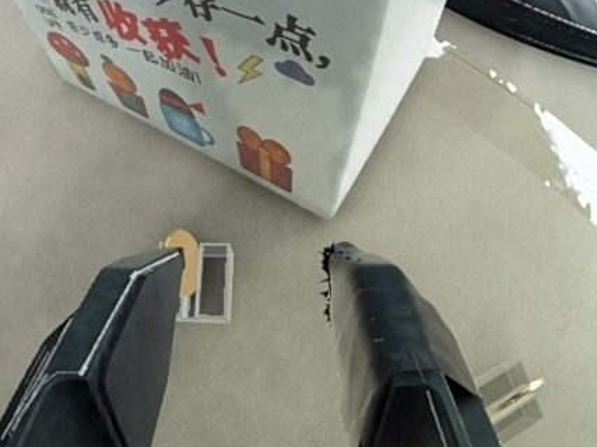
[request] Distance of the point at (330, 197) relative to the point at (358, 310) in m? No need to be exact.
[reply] 0.10
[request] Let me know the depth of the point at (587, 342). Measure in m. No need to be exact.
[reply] 0.16
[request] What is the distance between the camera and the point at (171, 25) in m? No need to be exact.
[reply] 0.11
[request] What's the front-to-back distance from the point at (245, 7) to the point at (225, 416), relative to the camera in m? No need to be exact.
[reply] 0.06
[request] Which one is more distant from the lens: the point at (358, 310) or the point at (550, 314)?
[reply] point at (550, 314)
